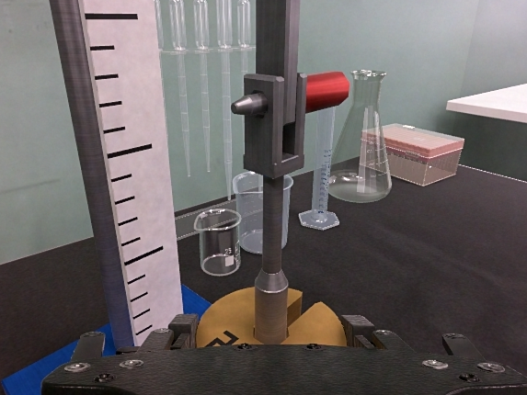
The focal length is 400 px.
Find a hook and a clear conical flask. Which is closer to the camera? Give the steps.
Hook: at (270, 60), depth ≈ 9.9 cm
Clear conical flask: at (365, 177), depth ≈ 45.9 cm
Compare the depths: 9.9 < 45.9
Closer: hook
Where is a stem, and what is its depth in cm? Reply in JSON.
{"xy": [265, 134], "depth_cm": 10.3}
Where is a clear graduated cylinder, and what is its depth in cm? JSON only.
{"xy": [323, 172], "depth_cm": 40.5}
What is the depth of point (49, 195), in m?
0.618
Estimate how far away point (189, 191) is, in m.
0.776
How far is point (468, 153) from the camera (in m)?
1.496
